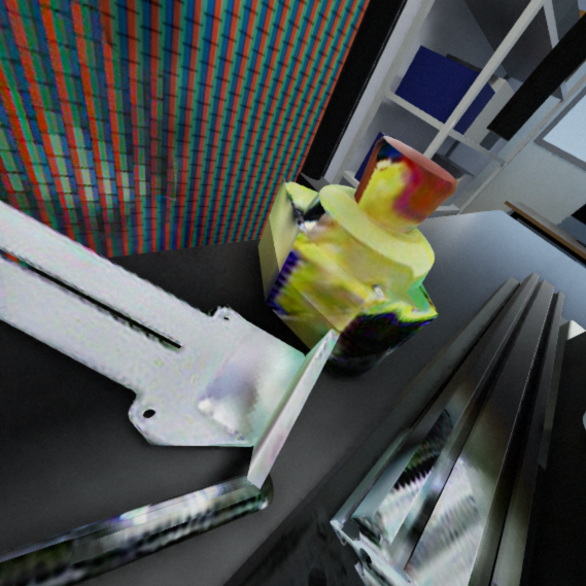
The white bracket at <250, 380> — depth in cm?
The depth is 11.0 centimeters.
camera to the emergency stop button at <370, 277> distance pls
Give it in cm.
Depth: 10.4 centimeters.
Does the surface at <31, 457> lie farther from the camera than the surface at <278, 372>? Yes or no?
no
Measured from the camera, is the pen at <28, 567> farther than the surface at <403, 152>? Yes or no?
no
